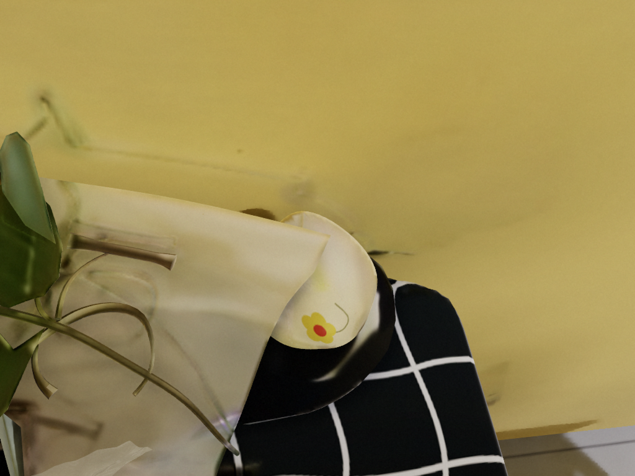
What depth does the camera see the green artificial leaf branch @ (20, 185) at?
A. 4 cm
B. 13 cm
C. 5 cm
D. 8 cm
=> B
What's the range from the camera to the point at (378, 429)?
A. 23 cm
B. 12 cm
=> A
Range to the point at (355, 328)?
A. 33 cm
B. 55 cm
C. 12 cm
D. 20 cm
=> D
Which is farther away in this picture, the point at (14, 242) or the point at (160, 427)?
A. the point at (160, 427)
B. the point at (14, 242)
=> A
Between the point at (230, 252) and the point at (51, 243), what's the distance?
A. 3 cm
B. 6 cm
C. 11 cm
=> B
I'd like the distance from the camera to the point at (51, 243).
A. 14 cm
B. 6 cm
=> A
